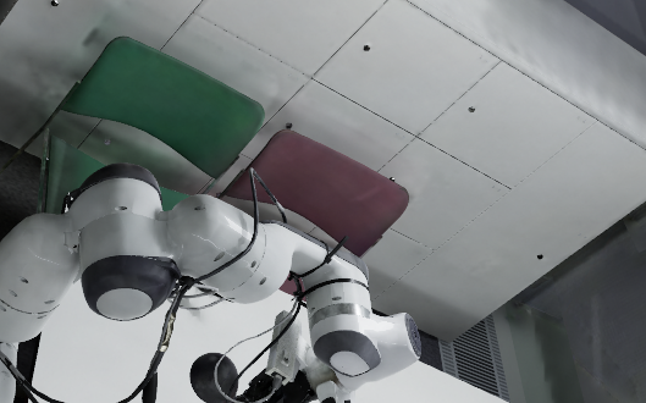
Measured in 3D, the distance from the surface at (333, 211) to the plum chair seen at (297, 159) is twenty-five centimetres.
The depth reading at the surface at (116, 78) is two hundred ninety-two centimetres.
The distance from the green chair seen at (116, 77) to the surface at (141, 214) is one hundred fifty-one centimetres.
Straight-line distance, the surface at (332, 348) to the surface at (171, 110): one hundred forty-nine centimetres.
